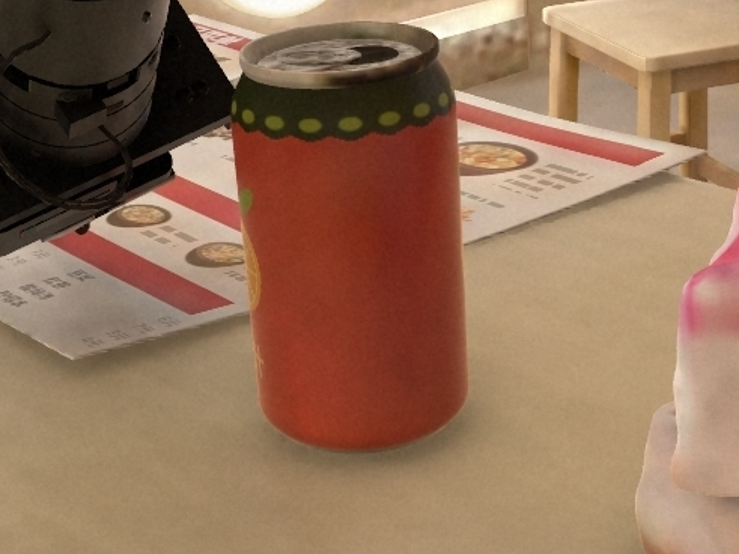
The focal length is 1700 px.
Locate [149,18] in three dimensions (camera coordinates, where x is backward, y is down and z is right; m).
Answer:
(-0.470, -0.071, -0.061)

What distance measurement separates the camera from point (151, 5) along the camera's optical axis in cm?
48.1

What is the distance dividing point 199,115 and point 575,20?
5.660ft

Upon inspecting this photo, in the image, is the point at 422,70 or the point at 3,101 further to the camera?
the point at 3,101

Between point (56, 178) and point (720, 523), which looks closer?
point (720, 523)

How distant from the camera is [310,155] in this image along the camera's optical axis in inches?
17.88

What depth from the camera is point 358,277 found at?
46.6cm

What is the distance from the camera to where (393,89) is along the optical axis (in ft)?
1.491

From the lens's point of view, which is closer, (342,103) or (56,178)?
(342,103)

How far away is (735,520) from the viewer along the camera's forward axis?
1.246 feet

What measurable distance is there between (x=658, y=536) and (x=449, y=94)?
0.136 metres

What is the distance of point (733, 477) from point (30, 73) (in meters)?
0.245

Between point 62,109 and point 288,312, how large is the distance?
0.320 feet

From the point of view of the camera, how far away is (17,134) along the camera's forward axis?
539 millimetres

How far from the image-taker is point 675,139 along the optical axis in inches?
95.65

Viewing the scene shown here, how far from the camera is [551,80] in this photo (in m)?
2.347

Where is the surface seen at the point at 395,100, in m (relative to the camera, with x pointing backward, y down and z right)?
(-0.454, -0.047, 0.007)
